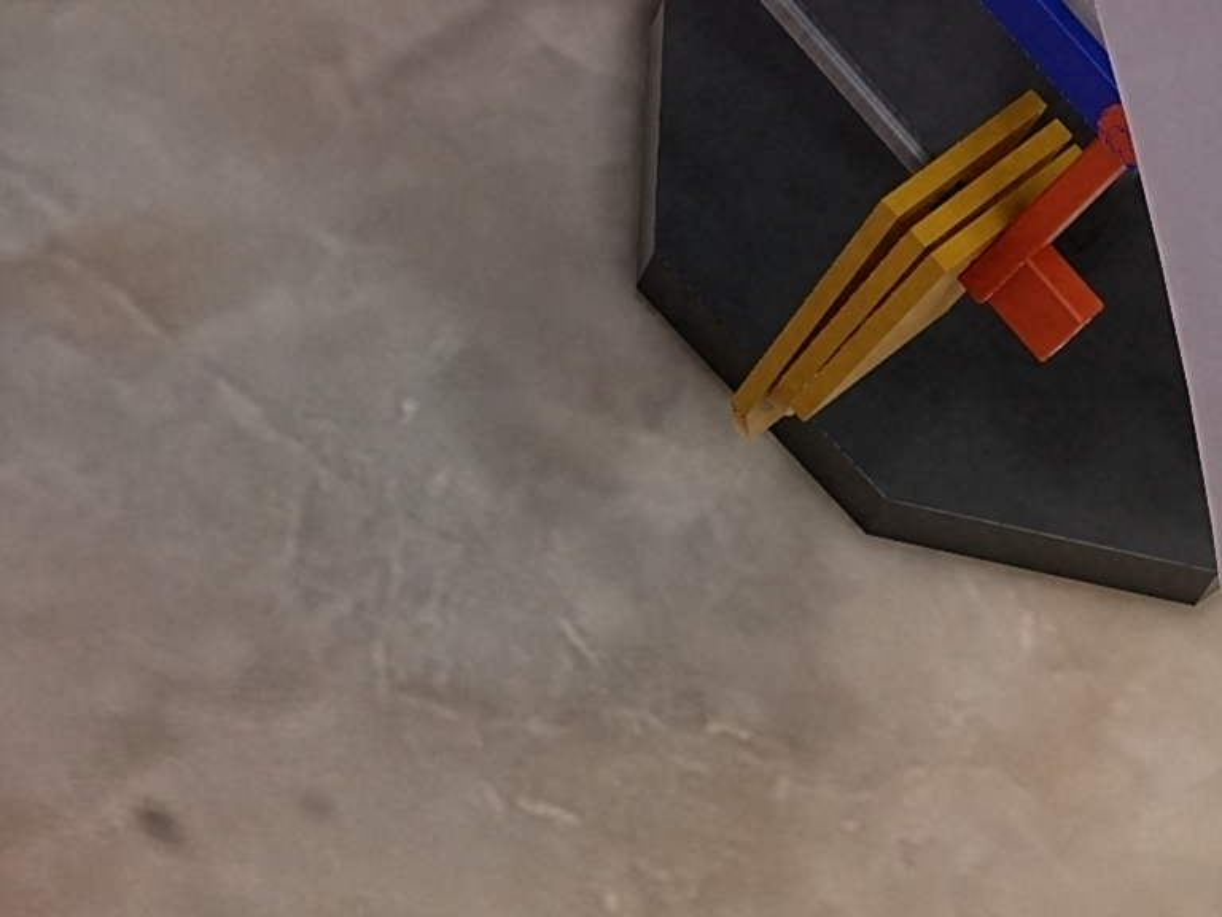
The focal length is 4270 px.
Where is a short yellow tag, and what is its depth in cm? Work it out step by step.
Position in the image: (904, 306)
Opposite edges: (802, 419), (1076, 144)
Size in the image = sqrt((1076 - 802)^2 + (419 - 144)^2) = 388 px
Actual size: about 6.6 cm
Distance = focal length * actual size / size in the image = 4270 * 6.6 / 388 = 72.6 cm
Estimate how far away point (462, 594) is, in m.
0.763
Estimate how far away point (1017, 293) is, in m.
0.707
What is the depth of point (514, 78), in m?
0.840
